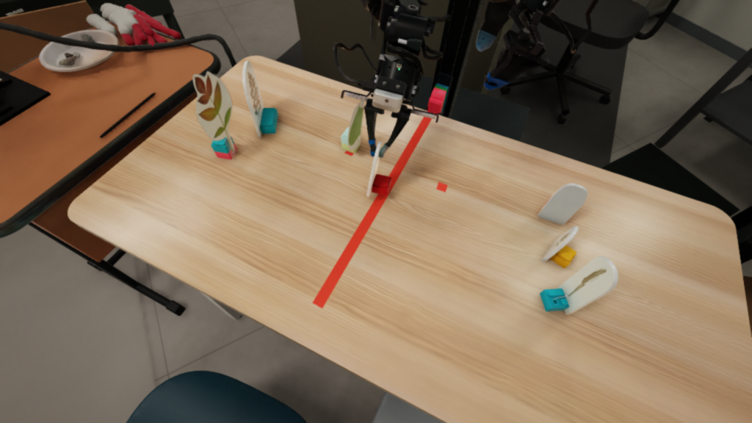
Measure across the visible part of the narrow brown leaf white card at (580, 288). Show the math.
True span ≈ 4.9 cm
Opposite edges: (572, 275), (589, 303)
Span in pixels = √((589 - 572)² + (303 - 275)²) = 33 px
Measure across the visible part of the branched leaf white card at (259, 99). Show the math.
True span ≈ 15.6 cm
Opposite edges: (247, 60), (270, 133)
Span in pixels = √((270 - 247)² + (133 - 60)²) = 77 px
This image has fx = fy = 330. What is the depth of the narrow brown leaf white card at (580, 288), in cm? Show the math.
Distance = focal length · true span / span in pixels = 330 · 4.9 / 33 = 49.0 cm
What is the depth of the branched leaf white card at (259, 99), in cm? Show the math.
Distance = focal length · true span / span in pixels = 330 · 15.6 / 77 = 66.9 cm
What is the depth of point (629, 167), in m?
1.589
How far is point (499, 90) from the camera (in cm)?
205.9
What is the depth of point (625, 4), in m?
1.715
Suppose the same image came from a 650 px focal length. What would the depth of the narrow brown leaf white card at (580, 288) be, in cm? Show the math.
Distance = focal length · true span / span in pixels = 650 · 4.9 / 33 = 96.5 cm
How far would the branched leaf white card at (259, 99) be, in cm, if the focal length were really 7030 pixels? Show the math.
Distance = focal length · true span / span in pixels = 7030 · 15.6 / 77 = 1424.3 cm
